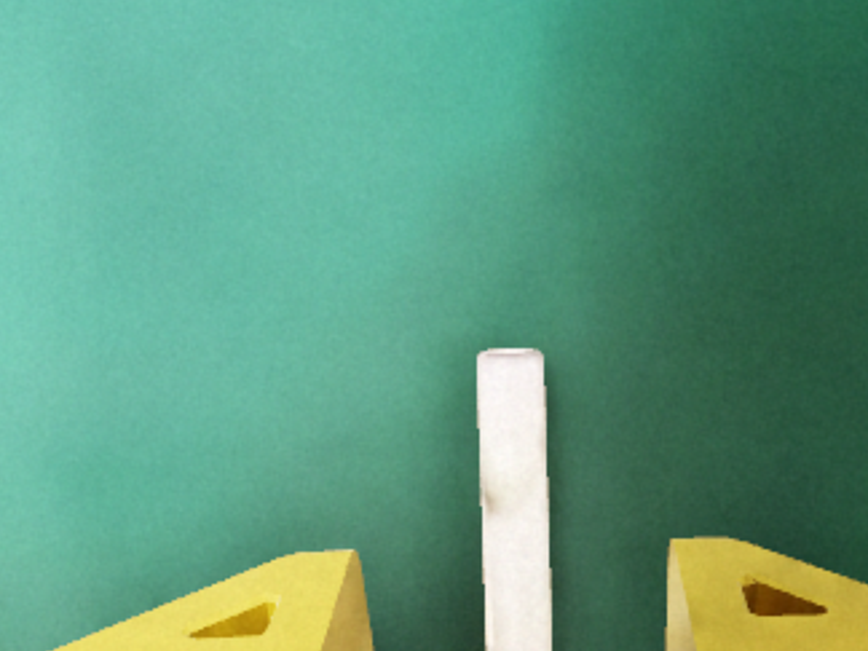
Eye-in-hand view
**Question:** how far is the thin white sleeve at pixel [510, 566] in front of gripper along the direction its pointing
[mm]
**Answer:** 11 mm

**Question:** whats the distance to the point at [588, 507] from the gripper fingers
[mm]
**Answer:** 22 mm

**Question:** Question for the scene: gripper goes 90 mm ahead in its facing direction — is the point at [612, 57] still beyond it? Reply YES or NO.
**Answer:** NO

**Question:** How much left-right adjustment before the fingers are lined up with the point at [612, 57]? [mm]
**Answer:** 8 mm right

